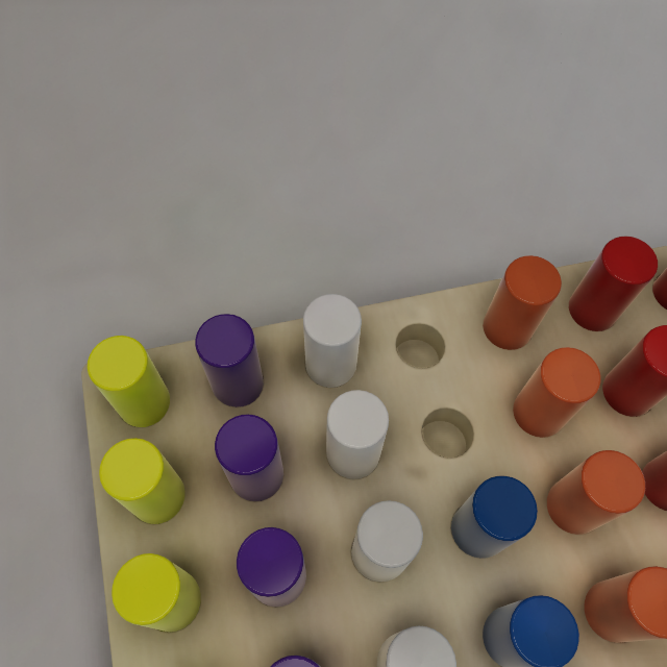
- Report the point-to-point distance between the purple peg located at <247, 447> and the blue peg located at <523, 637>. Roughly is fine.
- 7 cm
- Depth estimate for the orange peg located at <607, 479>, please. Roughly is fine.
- 17 cm
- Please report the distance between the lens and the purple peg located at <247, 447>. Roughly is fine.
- 17 cm
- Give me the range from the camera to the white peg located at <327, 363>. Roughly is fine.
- 19 cm
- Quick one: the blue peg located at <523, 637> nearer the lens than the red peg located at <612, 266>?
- Yes
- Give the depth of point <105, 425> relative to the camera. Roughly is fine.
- 20 cm
